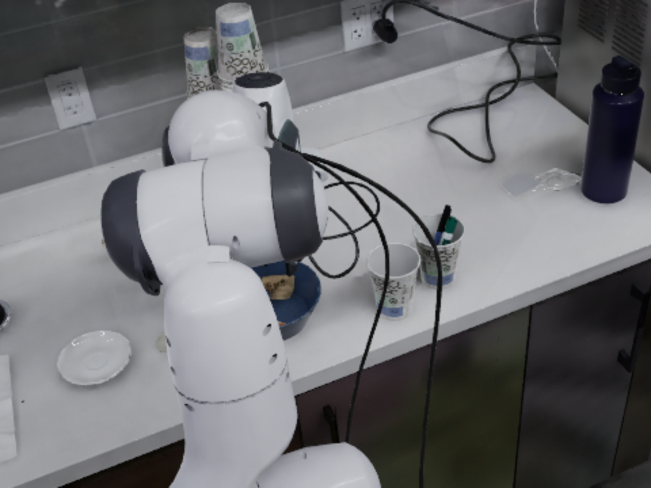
Work out which of point (x=518, y=389) and the side plate located at (x=82, y=363) is closer to the camera.
=> the side plate located at (x=82, y=363)
Work out which of point (x=98, y=6) and point (x=431, y=155) is closer to the camera.
=> point (x=98, y=6)
Need depth of the dark blue water bottle located at (x=602, y=147) from the camera.
=> 1.69 meters
Checking: how far is the dark blue water bottle located at (x=602, y=147) from the side plate located at (x=82, y=363)?
=> 1.01 meters
Point (x=593, y=195) is how far from the camera?
=> 1.76 meters
Give me the range from the camera to point (x=141, y=106).
=> 1.78 meters
